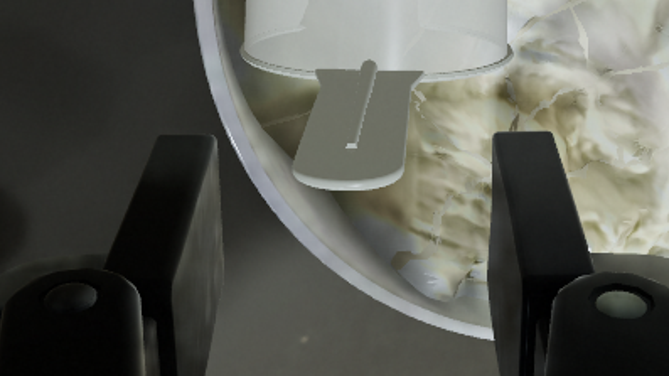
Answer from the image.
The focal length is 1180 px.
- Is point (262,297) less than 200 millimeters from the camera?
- no
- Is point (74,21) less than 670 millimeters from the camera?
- yes
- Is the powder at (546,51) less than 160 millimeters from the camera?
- no
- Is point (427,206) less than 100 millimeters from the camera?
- no
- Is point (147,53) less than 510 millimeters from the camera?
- yes
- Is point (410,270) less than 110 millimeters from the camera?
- no
